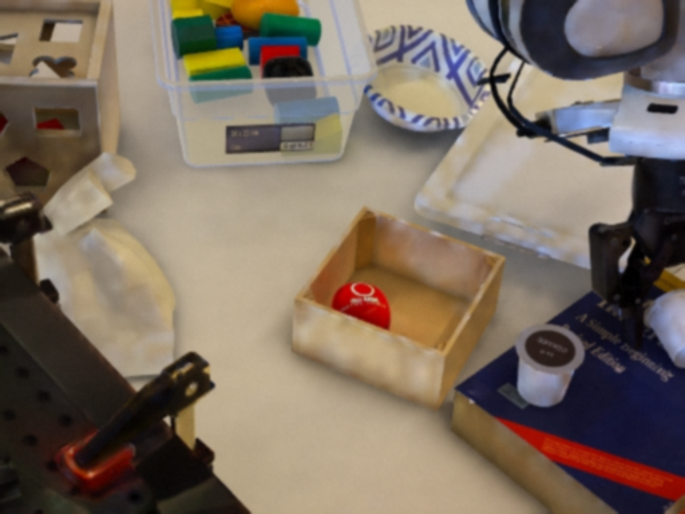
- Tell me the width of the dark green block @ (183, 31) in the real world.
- Approximately 0.05 m.
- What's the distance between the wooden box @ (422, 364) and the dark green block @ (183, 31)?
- Estimated: 0.51 m.
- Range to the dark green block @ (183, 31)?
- Roughly 1.40 m from the viewpoint.
